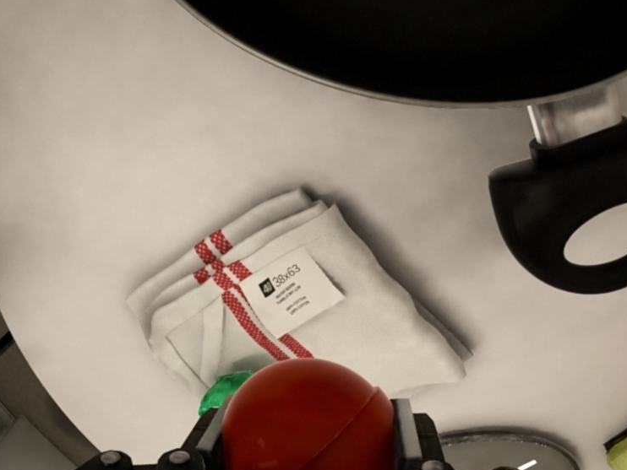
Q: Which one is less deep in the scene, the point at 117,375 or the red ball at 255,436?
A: The red ball at 255,436
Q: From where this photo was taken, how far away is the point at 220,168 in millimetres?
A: About 253mm
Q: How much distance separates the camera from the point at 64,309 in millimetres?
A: About 320mm
